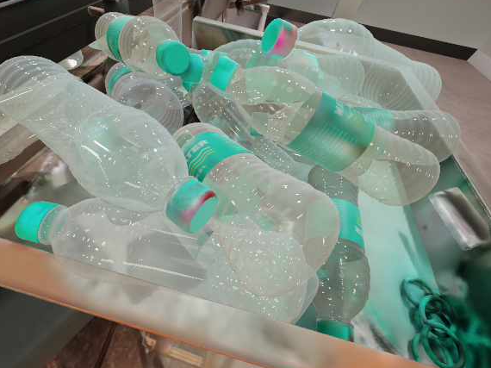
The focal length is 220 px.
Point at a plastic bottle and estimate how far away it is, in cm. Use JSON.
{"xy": [98, 152], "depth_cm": 13.2}
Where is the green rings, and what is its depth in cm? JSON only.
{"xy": [425, 337], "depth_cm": 22.2}
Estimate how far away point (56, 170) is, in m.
0.31
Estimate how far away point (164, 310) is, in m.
0.15
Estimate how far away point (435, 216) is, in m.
0.30
